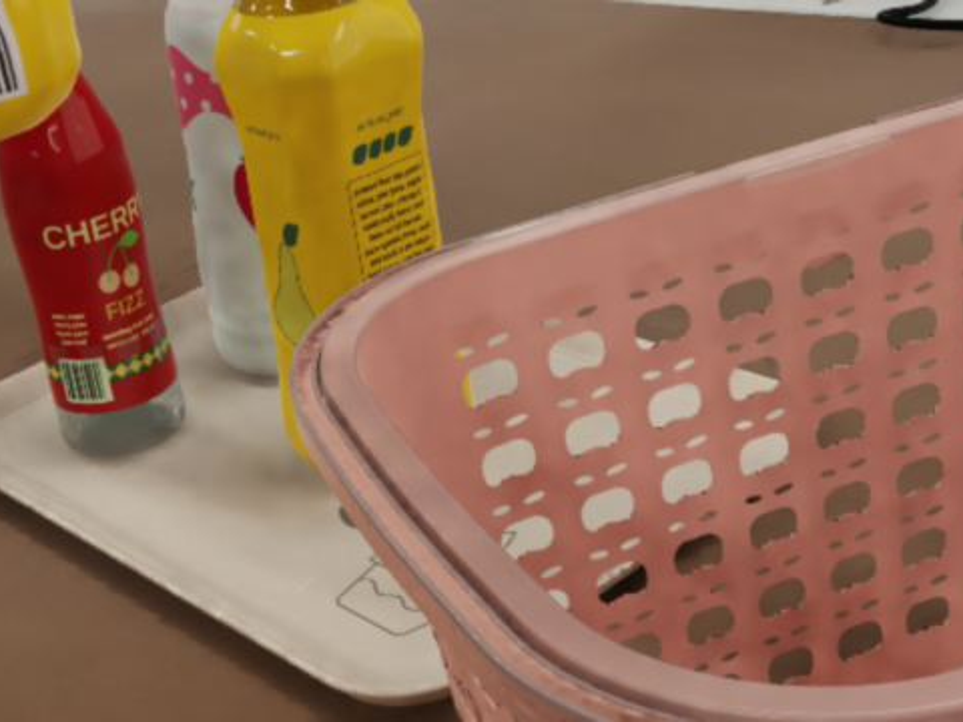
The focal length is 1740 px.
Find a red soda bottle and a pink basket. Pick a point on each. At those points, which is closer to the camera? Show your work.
Red soda bottle: pixel (97, 349), depth: about 65.7 cm
Pink basket: pixel (500, 628), depth: about 26.7 cm
Comparison: 26.7 < 65.7
Closer to the camera: pink basket
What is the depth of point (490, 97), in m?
1.012
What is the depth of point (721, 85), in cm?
96.8
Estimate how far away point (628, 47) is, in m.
1.055
